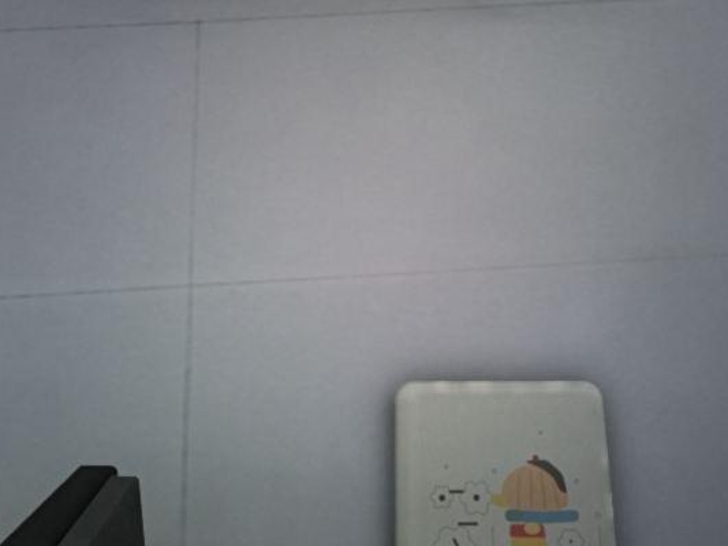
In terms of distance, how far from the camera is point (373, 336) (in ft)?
0.638

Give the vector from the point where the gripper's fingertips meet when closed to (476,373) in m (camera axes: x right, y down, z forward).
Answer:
(0.021, -0.002, 0.097)

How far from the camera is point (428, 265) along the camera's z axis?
20.0 cm

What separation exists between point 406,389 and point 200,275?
7.0 cm

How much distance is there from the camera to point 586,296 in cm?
19.6

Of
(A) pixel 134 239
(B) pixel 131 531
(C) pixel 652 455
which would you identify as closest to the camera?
(B) pixel 131 531

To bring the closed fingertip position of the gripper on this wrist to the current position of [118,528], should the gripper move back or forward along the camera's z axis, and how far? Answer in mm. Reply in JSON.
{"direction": "back", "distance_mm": 20}

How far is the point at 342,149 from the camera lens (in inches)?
8.30

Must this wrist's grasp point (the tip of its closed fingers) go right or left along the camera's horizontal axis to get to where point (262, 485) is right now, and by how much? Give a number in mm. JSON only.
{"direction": "left", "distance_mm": 38}

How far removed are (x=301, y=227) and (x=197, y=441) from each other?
0.068 meters

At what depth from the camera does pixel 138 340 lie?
7.73 inches

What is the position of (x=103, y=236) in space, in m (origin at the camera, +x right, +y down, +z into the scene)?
(-0.079, -0.011, 0.205)

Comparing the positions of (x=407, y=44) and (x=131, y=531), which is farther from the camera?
(x=407, y=44)

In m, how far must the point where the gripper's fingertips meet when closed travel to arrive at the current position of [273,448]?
0.101

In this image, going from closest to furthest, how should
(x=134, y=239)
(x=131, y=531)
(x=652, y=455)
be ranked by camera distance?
(x=131, y=531) → (x=652, y=455) → (x=134, y=239)

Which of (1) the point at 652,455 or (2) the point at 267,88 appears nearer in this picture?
(1) the point at 652,455

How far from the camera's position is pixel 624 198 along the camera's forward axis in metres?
0.203

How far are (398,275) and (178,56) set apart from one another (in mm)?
103

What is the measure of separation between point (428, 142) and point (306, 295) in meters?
0.061

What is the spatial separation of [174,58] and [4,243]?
3.09 inches

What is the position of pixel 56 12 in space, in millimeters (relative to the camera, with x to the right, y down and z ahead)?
(-102, -87, 228)

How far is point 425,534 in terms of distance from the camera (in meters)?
0.173

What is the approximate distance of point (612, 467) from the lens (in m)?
0.182

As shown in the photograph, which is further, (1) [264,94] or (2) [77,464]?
(1) [264,94]

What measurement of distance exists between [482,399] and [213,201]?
0.327 feet

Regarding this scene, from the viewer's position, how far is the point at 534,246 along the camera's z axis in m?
0.200

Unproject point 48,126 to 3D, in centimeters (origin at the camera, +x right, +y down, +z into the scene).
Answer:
(-10.0, -4.7, 21.6)
